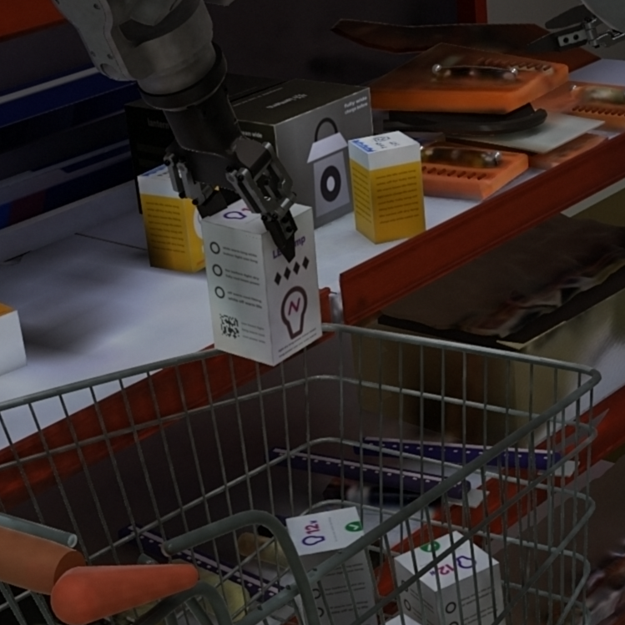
> What's the depth to the long tube light box at <56, 144> in meters? Round it.
1.9 metres
> What is the Euclidean distance between the long tube light box at <56, 144> and the orange pack at <403, 89> in meters? Round it.
0.4 metres
> From the camera's viewpoint, is the white box at <272, 323> closer in than the orange pack at <403, 89>?
Yes
> Say how far the white box at <272, 323> is from the surface at <565, 127>. (in meters) Round it.
0.7 metres
> What is the true 3D distance from the surface at <395, 158> to the surface at <41, 233> in meters? Round it.
0.4 metres
> I'm trying to figure out if the surface at <11, 197> or the surface at <512, 40> is closer to the camera. Which?
The surface at <11, 197>
> The surface at <565, 127> — depth in meters? Round it.
1.9 metres
> Tell me how far into the scene the surface at <56, 239> sits, measured from the camera. (in meters) Round it.
1.8 metres
